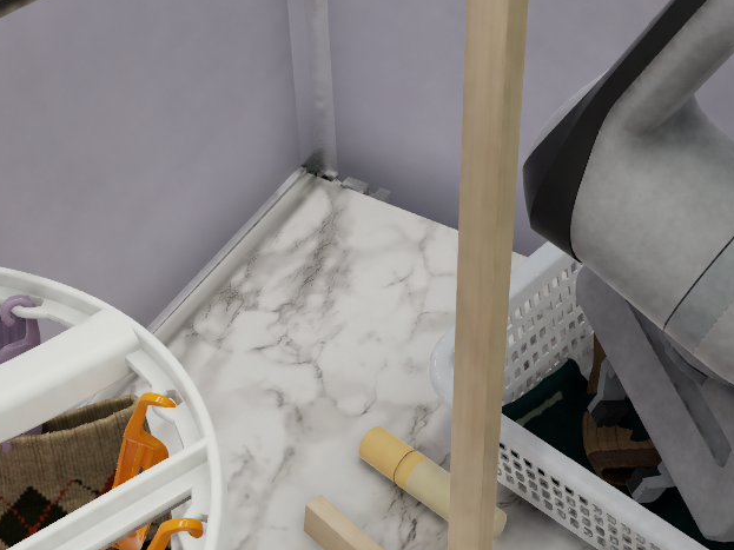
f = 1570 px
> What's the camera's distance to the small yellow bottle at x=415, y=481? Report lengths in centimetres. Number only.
100.7
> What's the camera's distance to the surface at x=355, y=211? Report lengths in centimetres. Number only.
122.7
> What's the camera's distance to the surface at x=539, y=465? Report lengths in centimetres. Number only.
90.8
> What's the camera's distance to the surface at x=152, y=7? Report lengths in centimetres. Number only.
100.8
